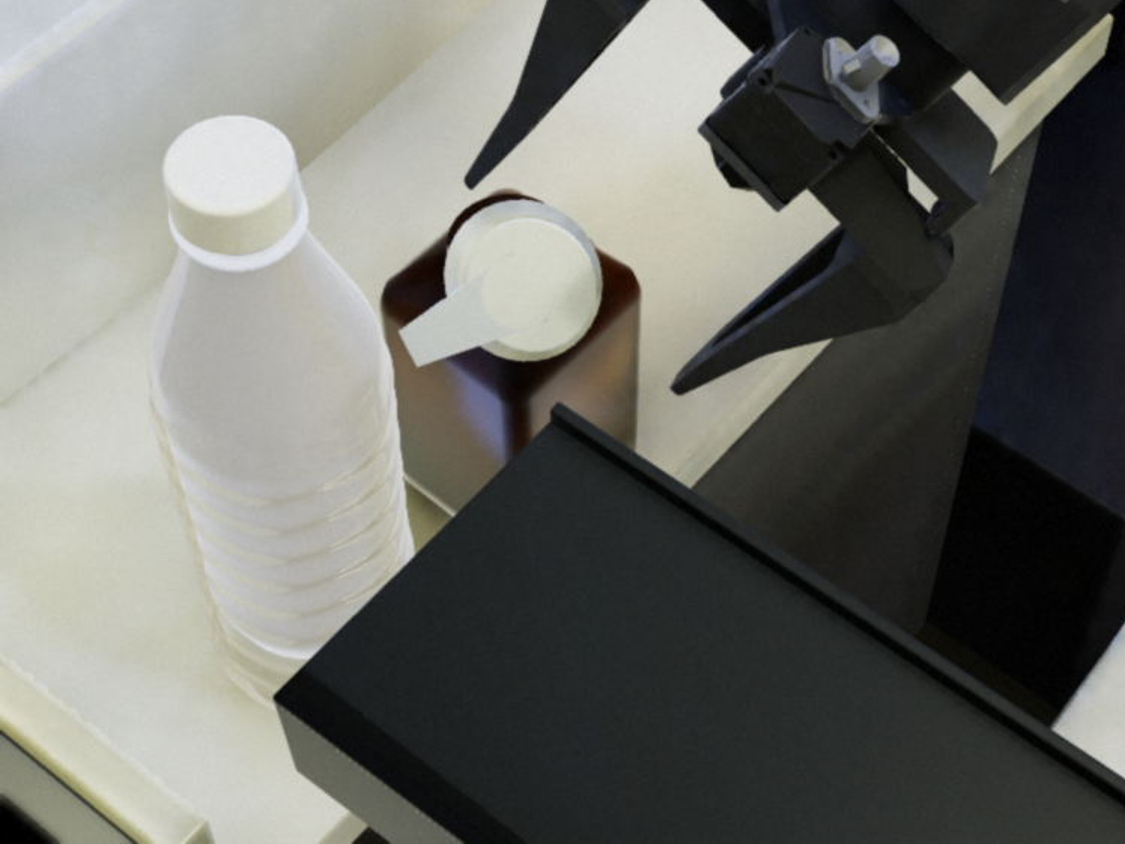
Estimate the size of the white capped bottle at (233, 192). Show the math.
Real size ~ 3.3 cm
Opposite edges: (219, 117), (246, 253)
Size in the image = sqrt((246 - 219)**2 + (253 - 117)**2) = 139 px
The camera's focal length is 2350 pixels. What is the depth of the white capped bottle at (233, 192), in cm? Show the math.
Distance = focal length * real size / size in the image = 2350 * 3.3 / 139 = 55.8 cm
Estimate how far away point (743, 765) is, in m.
0.43
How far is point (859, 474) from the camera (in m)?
1.01
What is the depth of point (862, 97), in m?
0.49
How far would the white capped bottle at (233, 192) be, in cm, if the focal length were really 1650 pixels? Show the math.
Distance = focal length * real size / size in the image = 1650 * 3.3 / 139 = 39.2 cm
